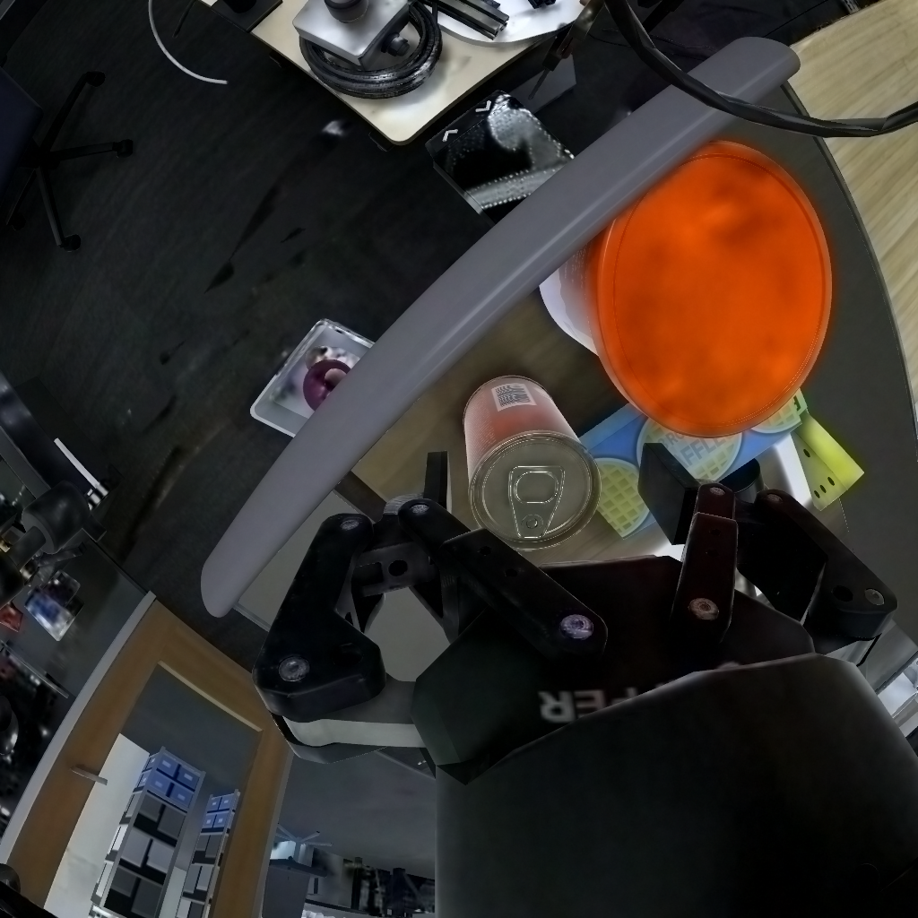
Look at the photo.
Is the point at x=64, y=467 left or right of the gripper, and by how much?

Left by 29 centimeters

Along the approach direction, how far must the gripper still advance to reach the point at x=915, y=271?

About 9 centimeters

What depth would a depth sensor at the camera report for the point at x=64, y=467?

About 21 centimeters

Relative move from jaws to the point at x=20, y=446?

Left by 30 centimeters, up by 0 centimeters and forward by 2 centimeters

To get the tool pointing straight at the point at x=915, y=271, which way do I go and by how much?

Right by 34 centimeters and up by 12 centimeters

